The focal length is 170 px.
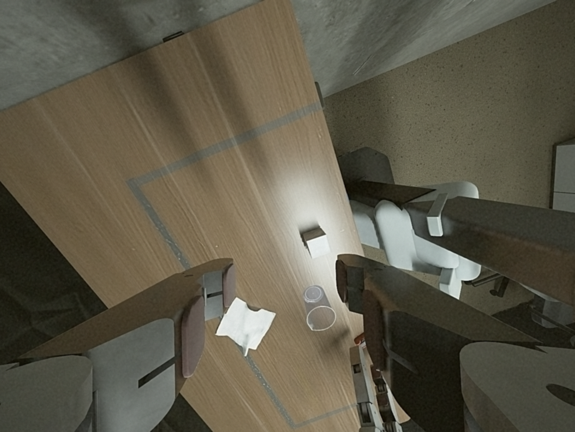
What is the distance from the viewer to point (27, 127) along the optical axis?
36.8cm

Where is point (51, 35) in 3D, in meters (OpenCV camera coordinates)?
(-0.378, -0.288, 0.280)

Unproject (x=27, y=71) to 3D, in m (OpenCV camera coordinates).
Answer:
(-0.471, -0.261, 0.316)

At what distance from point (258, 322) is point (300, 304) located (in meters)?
0.143

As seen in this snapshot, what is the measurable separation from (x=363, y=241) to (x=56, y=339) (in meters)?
0.968

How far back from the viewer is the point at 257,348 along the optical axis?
573mm

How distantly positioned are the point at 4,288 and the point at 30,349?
0.137 metres

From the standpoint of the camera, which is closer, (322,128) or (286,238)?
(322,128)

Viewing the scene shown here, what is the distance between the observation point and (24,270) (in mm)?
398

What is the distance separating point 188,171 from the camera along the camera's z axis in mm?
416

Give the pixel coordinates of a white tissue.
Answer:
[232,323]

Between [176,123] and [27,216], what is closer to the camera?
[176,123]

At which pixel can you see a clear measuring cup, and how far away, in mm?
(314,297), 472 mm

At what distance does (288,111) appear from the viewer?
401 mm

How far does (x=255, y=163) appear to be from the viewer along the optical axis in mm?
424

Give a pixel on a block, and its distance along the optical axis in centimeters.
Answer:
(320, 247), 44.0 centimeters

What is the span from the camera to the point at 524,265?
0.343 meters

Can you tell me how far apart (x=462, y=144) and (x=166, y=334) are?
205.2 centimetres

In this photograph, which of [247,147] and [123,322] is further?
[247,147]

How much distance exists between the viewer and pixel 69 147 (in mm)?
384
